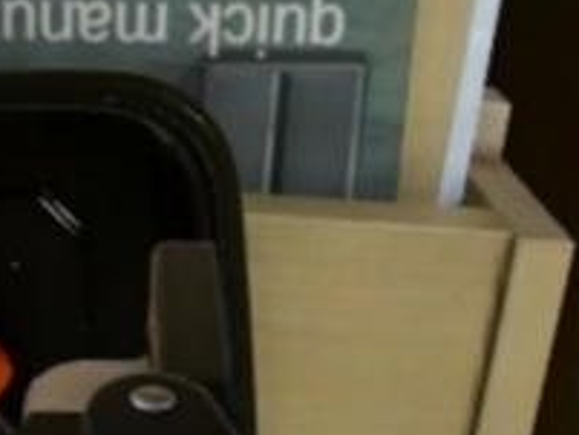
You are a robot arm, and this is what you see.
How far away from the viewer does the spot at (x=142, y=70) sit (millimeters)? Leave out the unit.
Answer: 420
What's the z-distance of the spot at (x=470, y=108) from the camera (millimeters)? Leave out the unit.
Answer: 441
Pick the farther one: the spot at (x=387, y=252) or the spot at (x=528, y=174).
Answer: spot at (x=528, y=174)
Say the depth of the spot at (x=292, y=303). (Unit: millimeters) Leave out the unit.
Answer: 417
